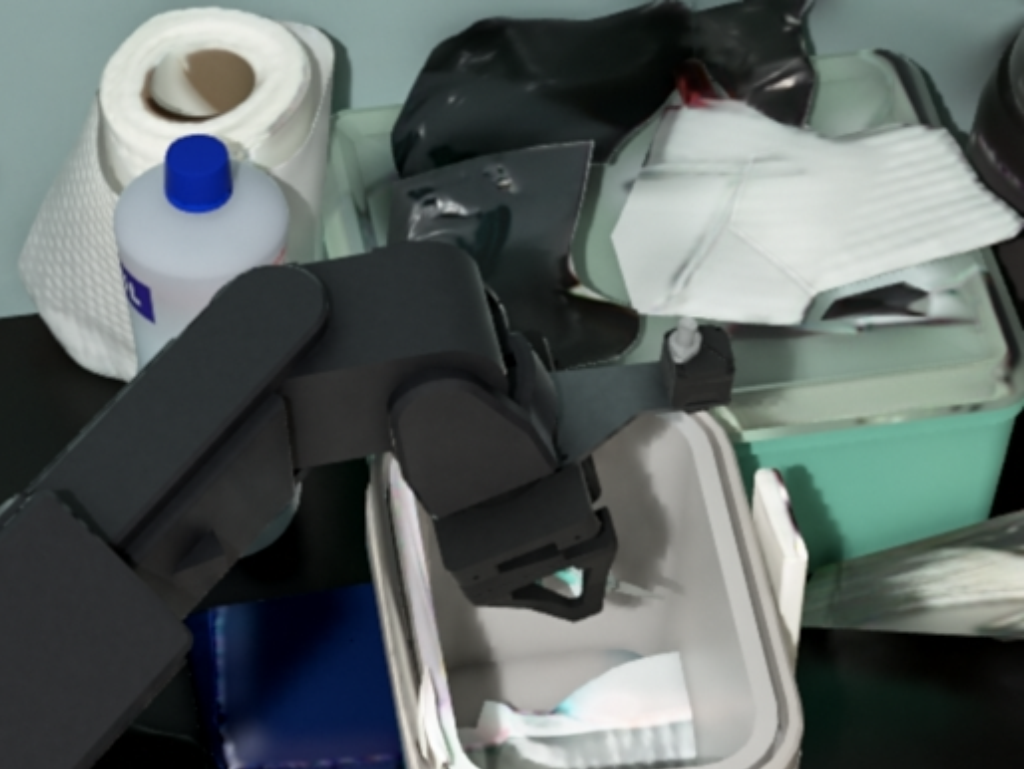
I need the width of the blue bottle cap.
=> approximately 0.1 ft
Judging from the image, how far is the blue bottle cap at 208,166 from the white folded sheet at 803,206?
=> approximately 1.0 ft
